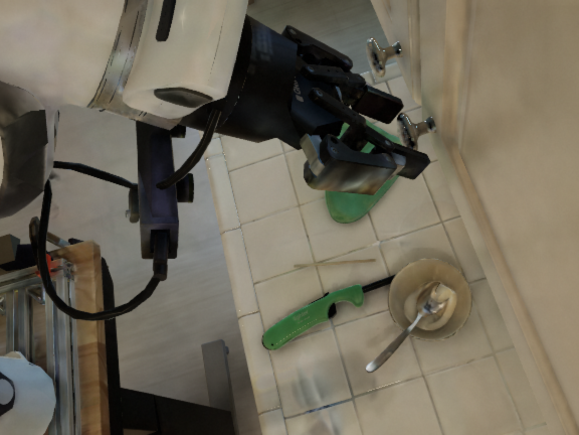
Query: Estimate the real-world distance between the spoon near (423,309) and the surface at (293,164).
Result: The vector from the spoon near (423,309) to the surface at (293,164) has a length of 36.0 cm.
Query: How much farther off is the surface at (251,147) than the green long lighter near (299,317)?
Result: Seen from the camera, the surface at (251,147) lies further off than the green long lighter near (299,317) by about 16.7 cm.
Query: For my depth test, please say which of the surface at (52,152) and the spoon near (423,309) is the farther object.
Result: Comparing the spoon near (423,309) and the surface at (52,152), the more distant object is the spoon near (423,309).
Query: Based on this photo, what's the distance between the surface at (518,366) and the green long lighter near (299,317)?
Result: A string stretched from the surface at (518,366) to the green long lighter near (299,317) would measure 34.1 cm.
Query: How much larger is the depth of the surface at (293,164) than that of the surface at (518,366)?
Result: From the viewpoint, the surface at (293,164) is farther than the surface at (518,366) by approximately 21.2 cm.
Query: What's the length of the vector from the surface at (212,191) to the surface at (100,91)?
Result: The surface at (212,191) and the surface at (100,91) sit about 75.4 cm from each other.
Query: Which is further off, the surface at (212,191) or the surface at (558,288)?
Result: Between the surface at (212,191) and the surface at (558,288), the more distant from the lens is the surface at (212,191).
Query: Is the surface at (100,91) in excess of 12 cm from the lens? True or false?
Result: true
